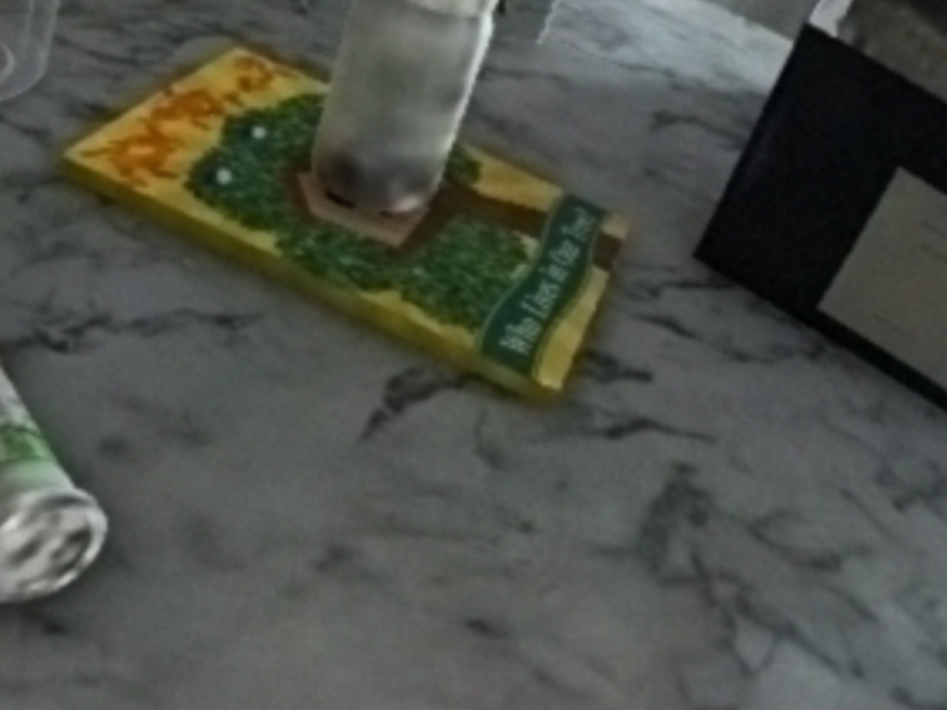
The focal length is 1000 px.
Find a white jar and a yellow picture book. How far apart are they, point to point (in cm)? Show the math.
White jar: at (366, 115), depth ≈ 33.9 cm
Yellow picture book: at (456, 256), depth ≈ 36.0 cm
Offset across the image ≈ 5.7 cm
Depth offset = 36.0 - 33.9 = 2.1 cm
Distance = sqrt(offset across the image^2 + depth offset^2) = sqrt(5.7^2 + 2.1^2) = 6.1 cm
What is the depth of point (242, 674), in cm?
22.2
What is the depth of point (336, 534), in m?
0.262
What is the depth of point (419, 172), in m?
0.357
